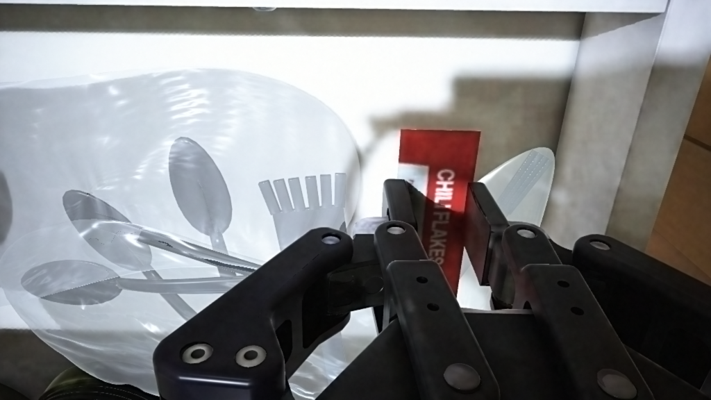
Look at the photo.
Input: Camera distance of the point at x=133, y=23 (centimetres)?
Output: About 18.9 centimetres.
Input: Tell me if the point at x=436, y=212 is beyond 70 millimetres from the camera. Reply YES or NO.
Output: YES.
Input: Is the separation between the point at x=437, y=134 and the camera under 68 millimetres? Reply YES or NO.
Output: NO.
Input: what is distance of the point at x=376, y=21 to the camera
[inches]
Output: About 7.4 inches.
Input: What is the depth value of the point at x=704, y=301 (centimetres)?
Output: About 10.1 centimetres.
